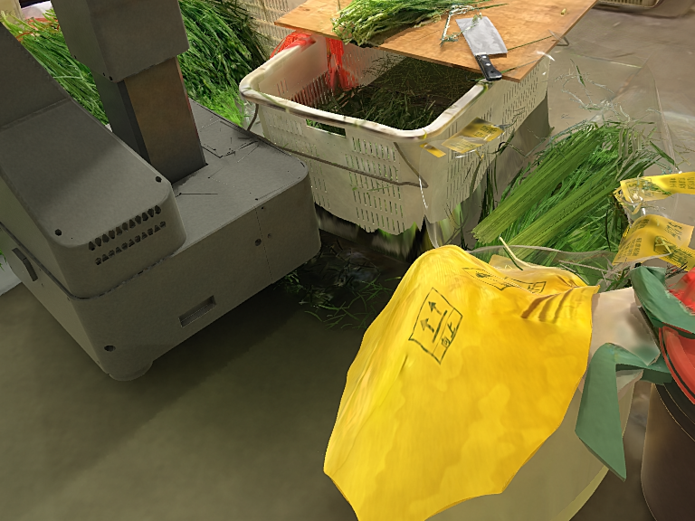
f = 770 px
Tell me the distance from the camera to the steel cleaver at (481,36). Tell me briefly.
Around 1.57 meters.
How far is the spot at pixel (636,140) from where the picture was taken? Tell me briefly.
I'd estimate 1.41 meters.
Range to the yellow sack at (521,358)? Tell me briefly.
Maybe 0.91 meters.
